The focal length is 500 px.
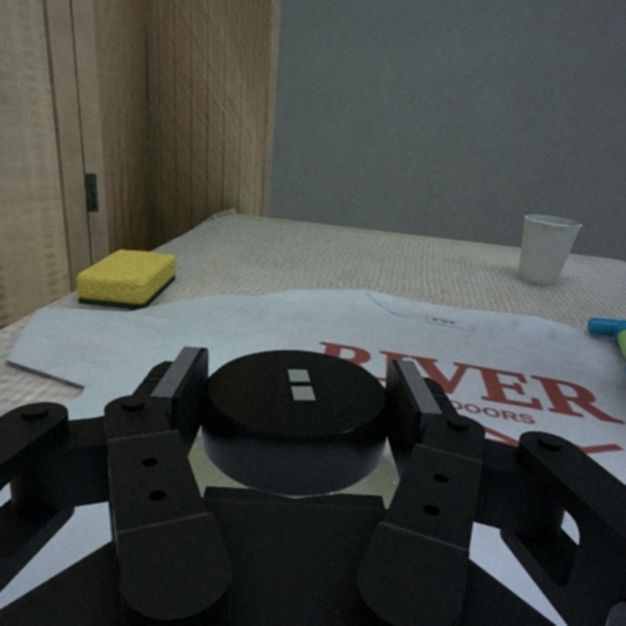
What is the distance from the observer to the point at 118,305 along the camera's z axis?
47.2 centimetres

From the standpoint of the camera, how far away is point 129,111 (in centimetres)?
63.9

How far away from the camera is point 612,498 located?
3.50 inches

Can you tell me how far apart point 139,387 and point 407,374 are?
72mm

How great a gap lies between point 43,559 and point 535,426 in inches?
11.54

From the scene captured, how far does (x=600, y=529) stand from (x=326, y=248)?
2.241ft

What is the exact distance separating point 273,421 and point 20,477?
0.057 metres

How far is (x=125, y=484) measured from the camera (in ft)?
0.245

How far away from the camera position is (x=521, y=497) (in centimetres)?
10.4

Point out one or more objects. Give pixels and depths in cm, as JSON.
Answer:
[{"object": "white cup", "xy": [544, 270], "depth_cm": 66.2}, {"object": "yellow sponge", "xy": [121, 277], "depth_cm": 46.5}]

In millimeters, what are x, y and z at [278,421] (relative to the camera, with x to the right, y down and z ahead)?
(-9, 28, 129)

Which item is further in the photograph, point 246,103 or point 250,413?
point 246,103

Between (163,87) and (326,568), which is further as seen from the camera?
(163,87)

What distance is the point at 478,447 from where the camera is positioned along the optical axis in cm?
10.2

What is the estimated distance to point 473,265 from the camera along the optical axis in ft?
2.436

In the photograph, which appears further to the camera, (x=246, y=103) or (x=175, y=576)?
(x=246, y=103)

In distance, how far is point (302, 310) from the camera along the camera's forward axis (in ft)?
1.615

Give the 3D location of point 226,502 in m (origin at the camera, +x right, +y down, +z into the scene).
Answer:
(-0.014, 0.031, 0.082)
